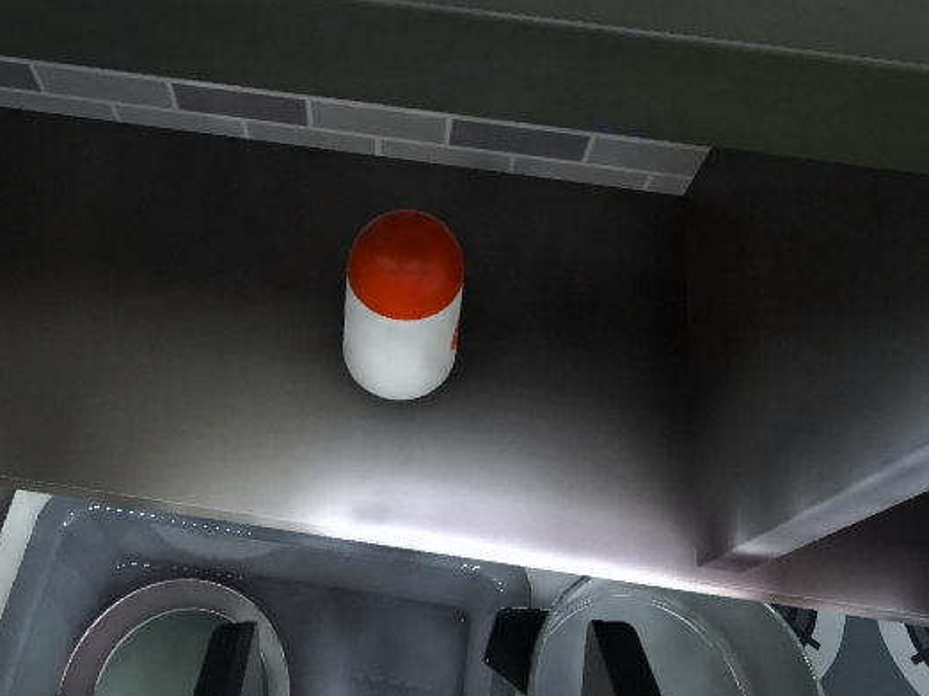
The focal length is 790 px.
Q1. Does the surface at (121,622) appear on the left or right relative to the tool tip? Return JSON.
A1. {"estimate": "left"}

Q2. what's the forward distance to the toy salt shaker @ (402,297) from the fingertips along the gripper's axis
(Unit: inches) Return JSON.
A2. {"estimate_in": 3.0}

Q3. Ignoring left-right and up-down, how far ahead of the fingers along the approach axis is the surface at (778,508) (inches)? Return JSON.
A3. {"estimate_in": 1.9}

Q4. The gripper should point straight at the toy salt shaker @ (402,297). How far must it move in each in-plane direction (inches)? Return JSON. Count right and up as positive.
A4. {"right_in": -0.1, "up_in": 1.5}

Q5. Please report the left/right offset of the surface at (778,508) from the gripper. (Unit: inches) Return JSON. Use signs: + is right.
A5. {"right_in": 3.1}

